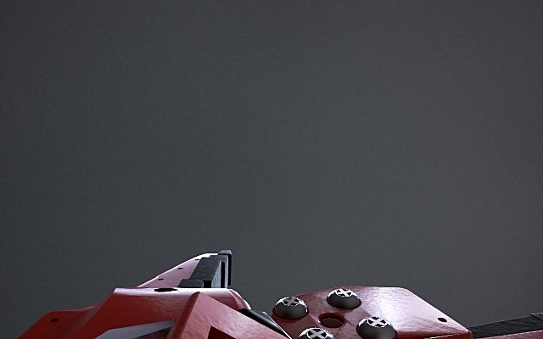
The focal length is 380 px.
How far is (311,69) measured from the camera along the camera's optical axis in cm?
203.1

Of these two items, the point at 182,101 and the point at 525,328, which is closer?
the point at 525,328

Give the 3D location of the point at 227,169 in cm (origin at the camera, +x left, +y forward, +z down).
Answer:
(24.5, 210.7, 0.2)

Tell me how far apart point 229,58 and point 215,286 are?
1.991 m

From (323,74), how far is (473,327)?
2.044 metres

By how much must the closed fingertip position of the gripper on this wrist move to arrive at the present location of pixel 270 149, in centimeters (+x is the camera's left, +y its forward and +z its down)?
(0.9, 195.6, -14.7)

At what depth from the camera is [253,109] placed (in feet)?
6.730

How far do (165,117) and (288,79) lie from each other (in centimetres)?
69.1

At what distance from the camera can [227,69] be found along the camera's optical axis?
2.001m

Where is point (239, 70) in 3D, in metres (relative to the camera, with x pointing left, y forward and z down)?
(0.170, 2.006, -0.528)

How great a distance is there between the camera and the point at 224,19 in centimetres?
195.0

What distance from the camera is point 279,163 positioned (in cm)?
212.0

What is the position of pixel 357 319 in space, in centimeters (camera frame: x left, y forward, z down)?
(-1.4, 6.0, 2.4)

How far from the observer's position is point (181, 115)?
2.031 metres

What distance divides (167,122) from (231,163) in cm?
40.8

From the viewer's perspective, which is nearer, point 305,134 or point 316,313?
point 316,313

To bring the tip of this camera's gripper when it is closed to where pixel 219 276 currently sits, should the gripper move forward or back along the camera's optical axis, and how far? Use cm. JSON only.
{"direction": "back", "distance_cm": 2.5}

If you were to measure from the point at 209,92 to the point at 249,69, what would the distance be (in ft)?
0.816

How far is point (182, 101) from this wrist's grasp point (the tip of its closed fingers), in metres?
1.973

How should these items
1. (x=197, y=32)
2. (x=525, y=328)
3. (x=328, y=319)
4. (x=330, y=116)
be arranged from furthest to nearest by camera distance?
(x=330, y=116) > (x=197, y=32) > (x=525, y=328) > (x=328, y=319)

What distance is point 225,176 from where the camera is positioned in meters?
2.113

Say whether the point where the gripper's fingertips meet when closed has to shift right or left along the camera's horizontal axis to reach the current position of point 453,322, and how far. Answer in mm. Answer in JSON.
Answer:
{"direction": "right", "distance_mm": 28}

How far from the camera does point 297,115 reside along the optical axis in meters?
2.074

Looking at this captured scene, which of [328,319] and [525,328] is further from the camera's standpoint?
[525,328]

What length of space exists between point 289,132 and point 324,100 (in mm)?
260

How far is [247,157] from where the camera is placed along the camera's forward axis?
2.100 metres

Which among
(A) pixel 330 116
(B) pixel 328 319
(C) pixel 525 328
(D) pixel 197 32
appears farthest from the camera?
(A) pixel 330 116
